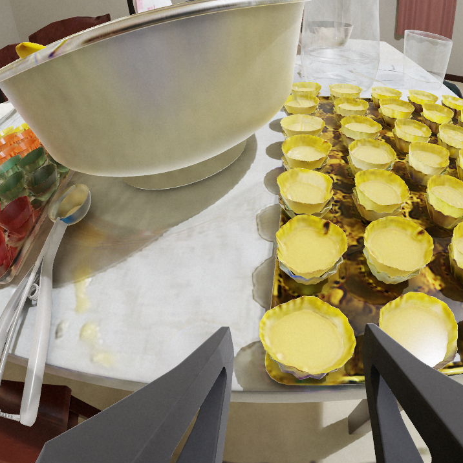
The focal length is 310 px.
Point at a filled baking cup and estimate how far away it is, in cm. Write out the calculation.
Location: (295, 332)
Edge pixels: (268, 353), (347, 320)
Apparent size = √((347 − 268)² + (353 − 320)²) = 86 px
Physical size ≈ 3.9 cm
Distance = focal length × physical size / apparent size = 310 × 3.9 / 86 = 14.1 cm
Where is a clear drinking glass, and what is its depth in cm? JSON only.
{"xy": [425, 71], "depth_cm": 39.6}
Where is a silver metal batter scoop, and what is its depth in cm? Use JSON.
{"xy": [71, 204], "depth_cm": 24.4}
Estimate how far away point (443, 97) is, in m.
0.332
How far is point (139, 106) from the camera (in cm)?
14.3
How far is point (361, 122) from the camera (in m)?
0.283
